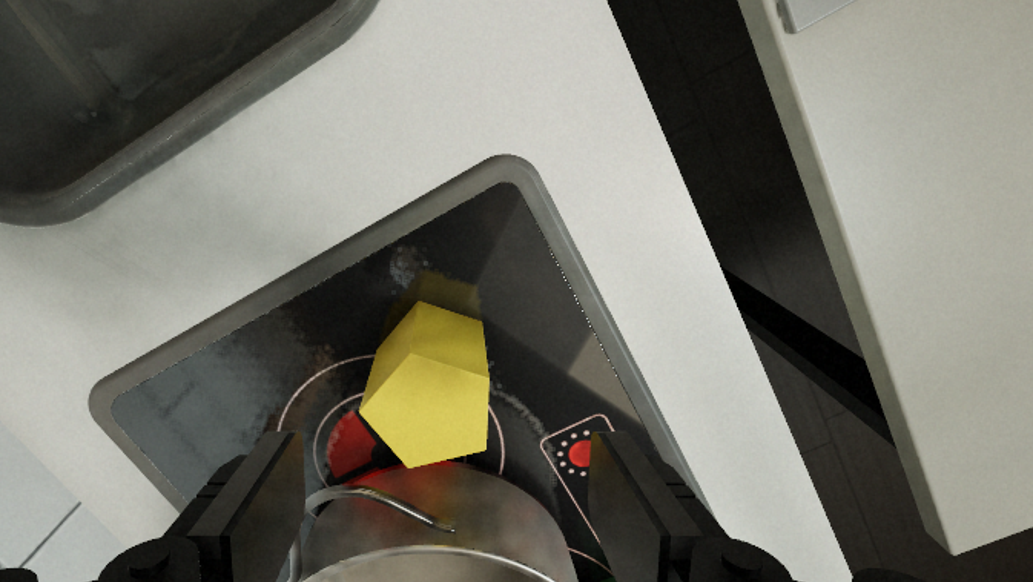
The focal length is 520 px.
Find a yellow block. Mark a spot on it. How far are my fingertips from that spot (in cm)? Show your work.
Where the fingertips would meet: pixel (446, 474), depth: about 11.6 cm
Yellow block: pixel (438, 396), depth: about 15.3 cm
Forward = object depth - fingertip depth = 15.3 - 11.6 = 3.7 cm
Right of the fingertips: about -0.3 cm
Down from the fingertips: about -0.8 cm
Straight-line distance = sqrt(forward^2 + right^2 + down^2) = sqrt(3.7^2 + (-0.3)^2 + (-0.8)^2) = 3.8 cm
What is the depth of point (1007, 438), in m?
0.355
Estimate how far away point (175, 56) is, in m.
0.219
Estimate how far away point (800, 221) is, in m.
0.746
